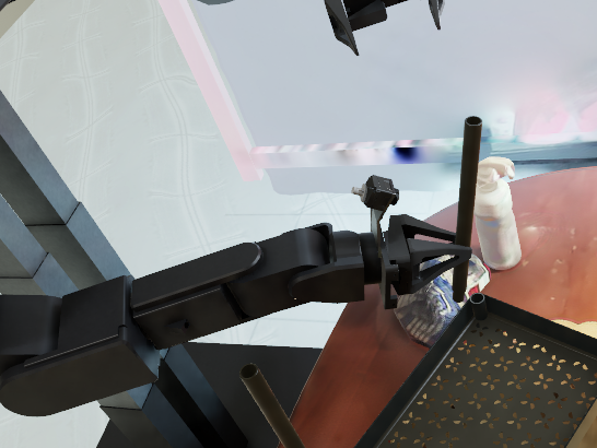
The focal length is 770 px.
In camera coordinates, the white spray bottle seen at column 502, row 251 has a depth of 99.0 centimetres.
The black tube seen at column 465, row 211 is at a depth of 79.3 centimetres.
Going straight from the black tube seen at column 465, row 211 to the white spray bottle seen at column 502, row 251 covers 22.3 centimetres.
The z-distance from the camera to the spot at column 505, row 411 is 83.5 centimetres.
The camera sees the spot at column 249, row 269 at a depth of 80.4 centimetres.
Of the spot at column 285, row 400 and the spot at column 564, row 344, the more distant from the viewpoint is the spot at column 285, row 400.
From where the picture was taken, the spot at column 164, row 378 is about 129.1 centimetres away.
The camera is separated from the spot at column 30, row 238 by 98.3 centimetres.
